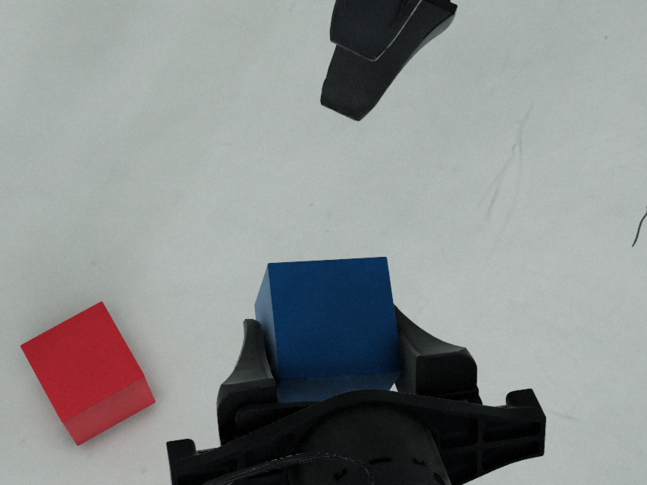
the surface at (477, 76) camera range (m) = 0.93
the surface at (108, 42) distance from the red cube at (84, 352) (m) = 0.23
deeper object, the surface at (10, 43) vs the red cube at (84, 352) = surface at (10, 43)
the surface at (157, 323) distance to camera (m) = 0.87
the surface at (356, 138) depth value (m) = 0.91
